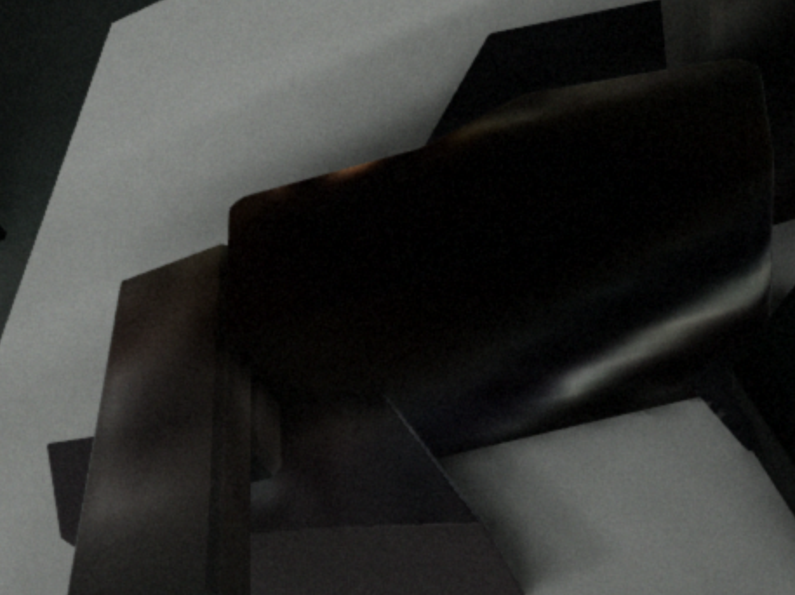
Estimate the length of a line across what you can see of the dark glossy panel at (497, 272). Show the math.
Real size ≈ 16.7 cm
Edge pixels: (226, 336), (772, 208)
Apparent size = sqrt((772 - 226)^2 + (336 - 208)^2) = 561 px
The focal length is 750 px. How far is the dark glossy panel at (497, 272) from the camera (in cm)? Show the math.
Distance = focal length * real size / apparent size = 750 * 16.7 / 561 = 22.3 cm
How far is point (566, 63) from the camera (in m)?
0.414
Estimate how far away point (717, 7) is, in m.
0.229
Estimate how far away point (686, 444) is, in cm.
27.3
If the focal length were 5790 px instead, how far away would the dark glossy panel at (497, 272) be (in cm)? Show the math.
Distance = focal length * real size / apparent size = 5790 * 16.7 / 561 = 172.4 cm
